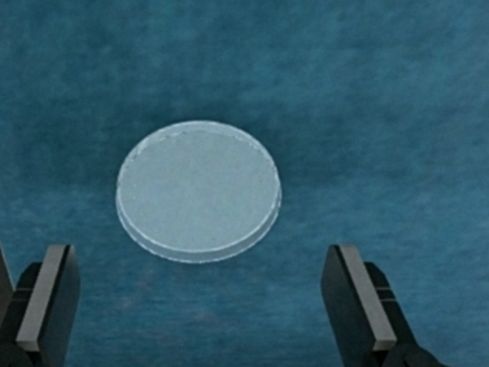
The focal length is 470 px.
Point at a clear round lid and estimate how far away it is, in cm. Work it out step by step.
Location: (200, 188)
Opposite edges: (116, 191), (281, 191)
Apparent size = 281 - 116 = 165 px
Actual size ~ 6.3 cm
Depth = focal length * actual size / apparent size = 470 * 6.3 / 165 = 17.9 cm
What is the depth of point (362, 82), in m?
0.16
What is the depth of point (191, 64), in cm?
15.2
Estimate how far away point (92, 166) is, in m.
0.17
